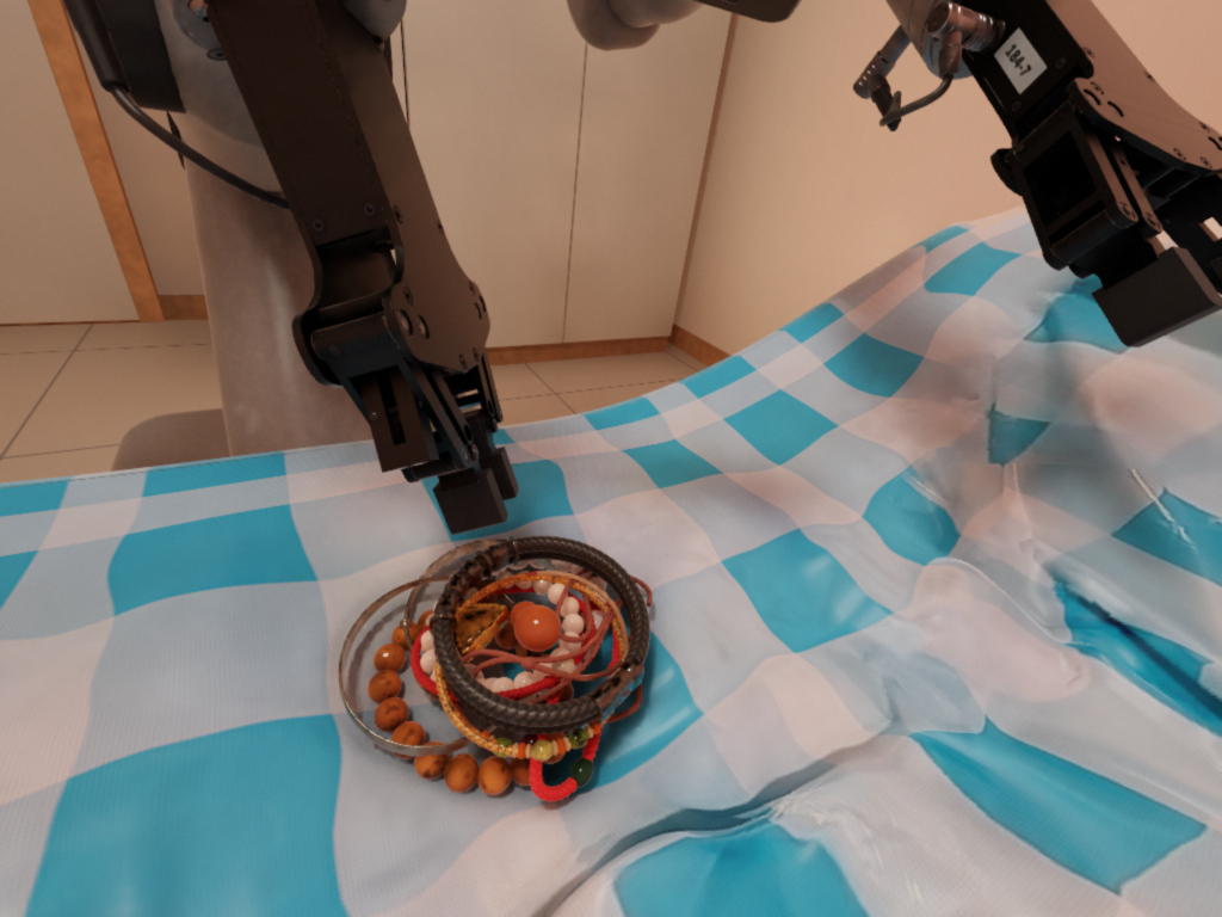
Jaw opening for the dark braided bangle seen at <581, 707>? 73 mm
So how far away from us is the brown bead bracelet seen at <386, 712> in this picture? 164 mm
How far away from the viewer does the red braided string bracelet seen at <580, 774> sit? 161 mm
